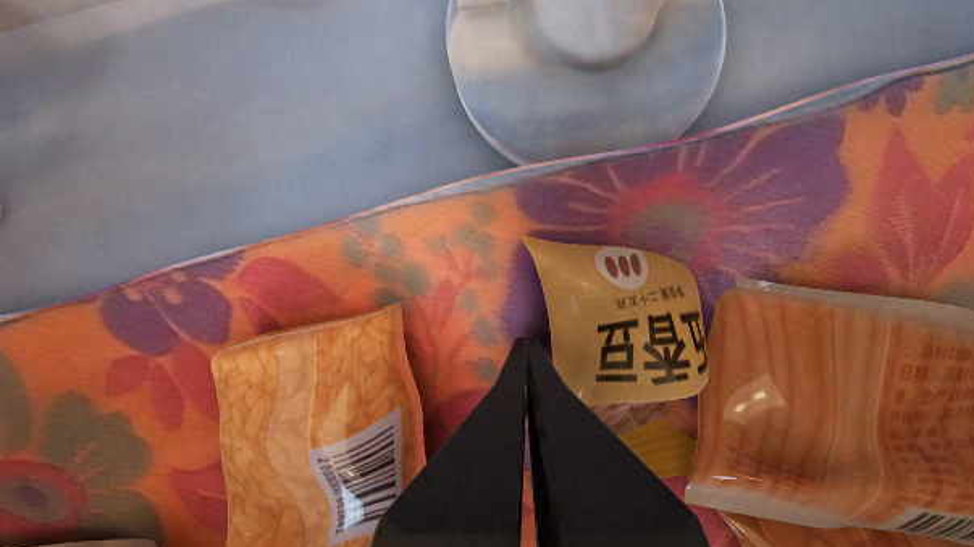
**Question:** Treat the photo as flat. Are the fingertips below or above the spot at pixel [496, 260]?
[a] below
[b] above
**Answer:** a

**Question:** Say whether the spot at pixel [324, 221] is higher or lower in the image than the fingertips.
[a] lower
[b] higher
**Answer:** b

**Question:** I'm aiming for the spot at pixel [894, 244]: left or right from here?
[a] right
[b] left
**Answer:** a

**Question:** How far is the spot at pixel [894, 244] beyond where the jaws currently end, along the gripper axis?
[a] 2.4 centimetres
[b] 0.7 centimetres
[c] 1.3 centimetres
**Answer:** a

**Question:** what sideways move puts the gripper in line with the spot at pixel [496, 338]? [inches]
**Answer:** left 0.4 inches

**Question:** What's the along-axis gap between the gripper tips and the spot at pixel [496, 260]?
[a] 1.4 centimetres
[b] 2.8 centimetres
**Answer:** a

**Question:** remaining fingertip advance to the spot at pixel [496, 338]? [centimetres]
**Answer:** 0.6 centimetres

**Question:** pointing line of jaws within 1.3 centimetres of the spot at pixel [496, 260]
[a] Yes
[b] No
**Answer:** b

